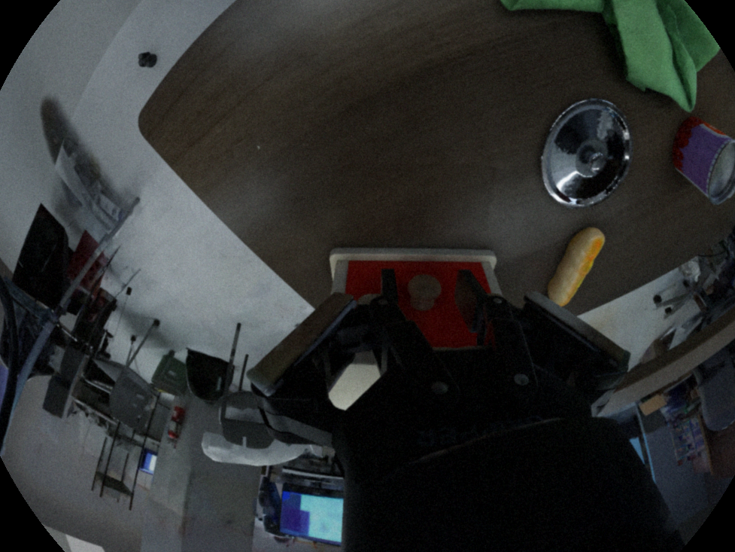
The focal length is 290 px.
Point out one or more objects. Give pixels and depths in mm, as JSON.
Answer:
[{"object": "purple red can", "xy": [677, 164], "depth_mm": 136}, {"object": "silver pot lid", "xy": [595, 136], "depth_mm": 149}, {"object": "yellow bread roll", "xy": [578, 257], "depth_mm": 214}]

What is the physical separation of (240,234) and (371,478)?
9.14 inches

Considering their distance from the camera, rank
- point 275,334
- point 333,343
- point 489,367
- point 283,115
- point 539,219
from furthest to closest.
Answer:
point 275,334 → point 539,219 → point 283,115 → point 333,343 → point 489,367

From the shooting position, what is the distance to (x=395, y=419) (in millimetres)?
70

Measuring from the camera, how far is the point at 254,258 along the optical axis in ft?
4.046

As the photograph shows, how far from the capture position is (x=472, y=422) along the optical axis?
2.63 inches

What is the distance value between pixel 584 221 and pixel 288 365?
0.877ft

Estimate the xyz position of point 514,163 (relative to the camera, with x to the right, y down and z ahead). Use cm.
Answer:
(10.7, -8.2, 17.9)

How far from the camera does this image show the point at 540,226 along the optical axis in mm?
216

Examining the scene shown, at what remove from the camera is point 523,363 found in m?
0.078

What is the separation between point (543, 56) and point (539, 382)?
0.621 ft

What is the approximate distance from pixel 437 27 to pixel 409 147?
0.277ft

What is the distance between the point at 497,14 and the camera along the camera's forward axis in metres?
0.106

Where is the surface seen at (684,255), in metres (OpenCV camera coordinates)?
(0.439, -0.027, 0.218)

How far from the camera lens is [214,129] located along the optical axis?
0.547 ft

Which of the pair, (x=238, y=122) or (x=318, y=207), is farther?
(x=318, y=207)

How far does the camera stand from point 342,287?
218mm

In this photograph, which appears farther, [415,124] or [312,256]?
[312,256]
